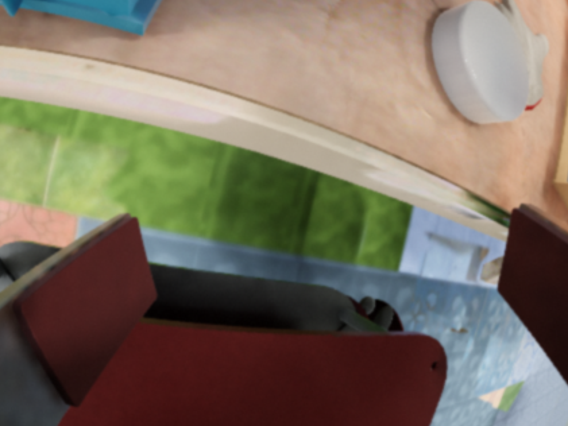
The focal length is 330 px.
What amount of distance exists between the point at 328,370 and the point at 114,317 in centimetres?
21.7

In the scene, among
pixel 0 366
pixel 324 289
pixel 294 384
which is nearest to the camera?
pixel 0 366

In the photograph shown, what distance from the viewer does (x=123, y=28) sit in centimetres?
14.7

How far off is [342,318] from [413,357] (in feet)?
0.580

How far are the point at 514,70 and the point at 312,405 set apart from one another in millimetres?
351

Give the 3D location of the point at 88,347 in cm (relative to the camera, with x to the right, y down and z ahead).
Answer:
(-4.0, 2.5, 5.4)

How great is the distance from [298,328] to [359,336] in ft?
0.642

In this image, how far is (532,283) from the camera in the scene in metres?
0.055

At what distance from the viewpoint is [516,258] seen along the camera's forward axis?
6.3 cm

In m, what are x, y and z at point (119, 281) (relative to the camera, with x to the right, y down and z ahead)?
(-0.038, 0.014, 0.068)

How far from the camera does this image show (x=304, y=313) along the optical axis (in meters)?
0.435

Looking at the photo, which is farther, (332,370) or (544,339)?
(332,370)

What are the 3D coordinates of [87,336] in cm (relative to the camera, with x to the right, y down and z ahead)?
(-4.0, 2.3, 5.4)

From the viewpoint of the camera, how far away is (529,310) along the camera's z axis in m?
0.055

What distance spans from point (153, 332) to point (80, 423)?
94 millimetres

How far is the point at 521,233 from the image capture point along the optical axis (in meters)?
0.061

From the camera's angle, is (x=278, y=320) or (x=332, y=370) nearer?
(x=332, y=370)

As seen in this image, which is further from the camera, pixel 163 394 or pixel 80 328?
pixel 163 394

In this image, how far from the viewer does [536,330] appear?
0.168ft

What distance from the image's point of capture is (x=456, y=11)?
21.3cm

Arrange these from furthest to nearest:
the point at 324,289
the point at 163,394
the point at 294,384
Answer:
the point at 324,289 > the point at 294,384 > the point at 163,394

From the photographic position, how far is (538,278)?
0.172 feet

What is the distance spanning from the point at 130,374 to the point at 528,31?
20.39 inches
